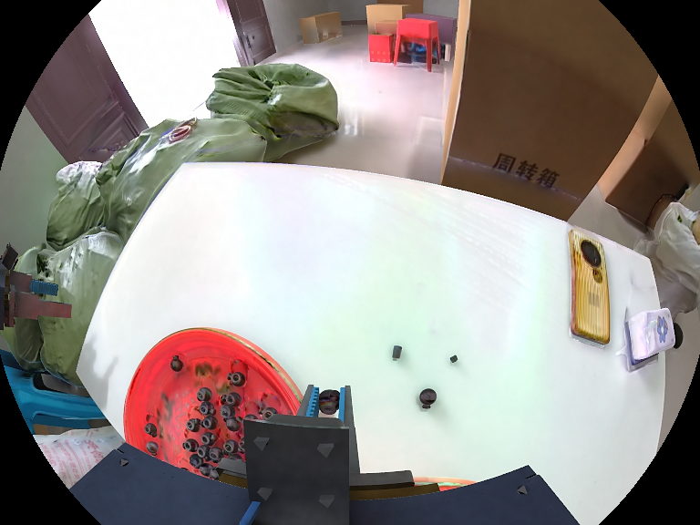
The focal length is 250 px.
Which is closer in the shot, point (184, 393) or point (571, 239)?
point (184, 393)

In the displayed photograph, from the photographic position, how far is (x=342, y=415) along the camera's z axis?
11.9cm

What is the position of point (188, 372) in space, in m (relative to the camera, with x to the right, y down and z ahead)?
(-0.194, 0.131, 0.235)

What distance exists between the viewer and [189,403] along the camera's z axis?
0.707ft

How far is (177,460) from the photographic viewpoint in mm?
178

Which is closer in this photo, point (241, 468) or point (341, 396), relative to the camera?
point (241, 468)

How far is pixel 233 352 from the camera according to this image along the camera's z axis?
23.8 cm

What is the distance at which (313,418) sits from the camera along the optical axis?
6.4 cm

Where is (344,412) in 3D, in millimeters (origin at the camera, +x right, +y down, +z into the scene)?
(-3, 83, 121)

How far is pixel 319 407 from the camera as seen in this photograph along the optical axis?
0.477 feet

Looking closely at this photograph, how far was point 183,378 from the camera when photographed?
0.231 metres

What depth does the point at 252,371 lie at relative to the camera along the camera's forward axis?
0.766ft

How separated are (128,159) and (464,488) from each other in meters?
1.083

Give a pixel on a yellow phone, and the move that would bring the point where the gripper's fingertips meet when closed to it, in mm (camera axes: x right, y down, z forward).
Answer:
[589, 253], offset (359, -102, 91)

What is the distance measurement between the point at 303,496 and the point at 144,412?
327 millimetres

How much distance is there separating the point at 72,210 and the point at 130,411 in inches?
43.15

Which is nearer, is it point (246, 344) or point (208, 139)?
point (246, 344)

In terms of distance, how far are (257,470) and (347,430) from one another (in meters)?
0.027
